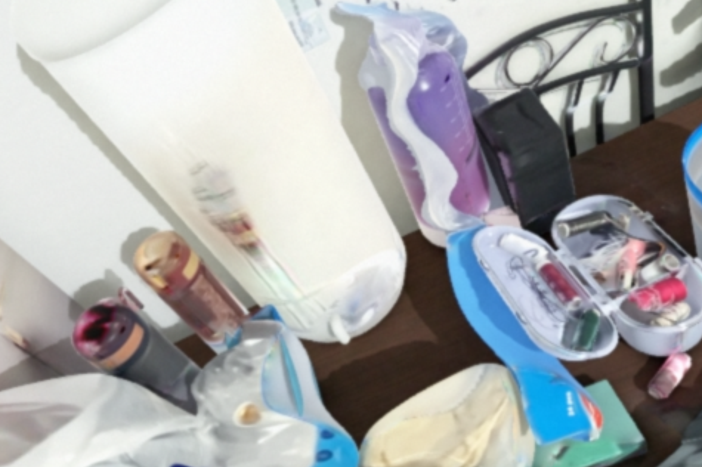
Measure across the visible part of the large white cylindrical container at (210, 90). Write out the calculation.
Real span ≈ 20.2 cm
Edge pixels: (122, 152), (305, 57)
Span in the image = √((305 − 122)² + (152 − 57)²) = 206 px
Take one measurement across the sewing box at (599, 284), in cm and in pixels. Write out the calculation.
Real span ≈ 19.8 cm
Edge pixels: (511, 311), (691, 257)
Span in the image = √((691 − 511)² + (311 − 257)²) = 188 px
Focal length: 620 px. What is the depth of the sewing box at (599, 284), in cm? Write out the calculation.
Depth = focal length × real span / span in the image = 620 × 19.8 / 188 = 65.3 cm
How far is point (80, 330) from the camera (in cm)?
65.6
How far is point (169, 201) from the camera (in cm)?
66.0
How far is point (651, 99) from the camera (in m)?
0.868
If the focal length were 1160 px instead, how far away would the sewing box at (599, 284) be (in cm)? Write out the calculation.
Depth = focal length × real span / span in the image = 1160 × 19.8 / 188 = 122.2 cm
